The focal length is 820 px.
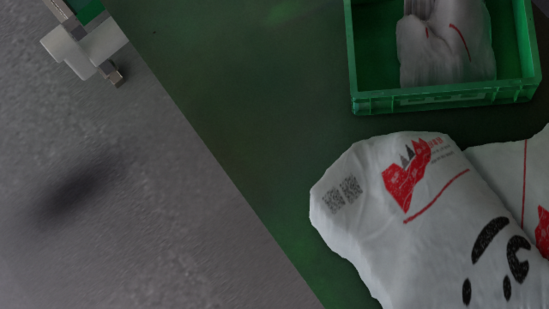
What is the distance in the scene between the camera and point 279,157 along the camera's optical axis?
1851 millimetres

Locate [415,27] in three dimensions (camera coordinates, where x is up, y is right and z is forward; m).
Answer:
(0.279, 0.311, 1.805)

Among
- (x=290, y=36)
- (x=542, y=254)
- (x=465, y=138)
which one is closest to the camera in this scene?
(x=542, y=254)

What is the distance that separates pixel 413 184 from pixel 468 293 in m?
0.25

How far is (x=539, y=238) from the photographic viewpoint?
169.7cm

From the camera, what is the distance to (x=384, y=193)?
1722 millimetres

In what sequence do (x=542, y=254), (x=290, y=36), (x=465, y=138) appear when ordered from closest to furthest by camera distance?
(x=542, y=254) < (x=465, y=138) < (x=290, y=36)

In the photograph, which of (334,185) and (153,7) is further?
(153,7)

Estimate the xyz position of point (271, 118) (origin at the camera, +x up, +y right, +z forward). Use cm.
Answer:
(8.2, -0.7, 187.9)

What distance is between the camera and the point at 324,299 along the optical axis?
175.1cm

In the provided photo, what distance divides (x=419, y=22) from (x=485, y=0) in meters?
0.20

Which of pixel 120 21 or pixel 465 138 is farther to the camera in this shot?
pixel 120 21

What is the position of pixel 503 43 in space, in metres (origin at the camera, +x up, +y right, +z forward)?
(0.252, 0.520, 1.857)

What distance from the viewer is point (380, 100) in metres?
1.76

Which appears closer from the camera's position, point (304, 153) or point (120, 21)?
point (304, 153)

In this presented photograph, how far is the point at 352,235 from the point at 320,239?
0.09m

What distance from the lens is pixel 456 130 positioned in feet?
5.97

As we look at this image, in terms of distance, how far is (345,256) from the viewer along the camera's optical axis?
1.75 metres

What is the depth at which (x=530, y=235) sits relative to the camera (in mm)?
1701

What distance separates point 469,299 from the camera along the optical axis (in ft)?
5.47

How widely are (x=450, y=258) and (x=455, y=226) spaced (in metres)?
0.07

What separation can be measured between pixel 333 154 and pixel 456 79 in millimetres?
318

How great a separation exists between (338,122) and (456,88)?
11.09 inches
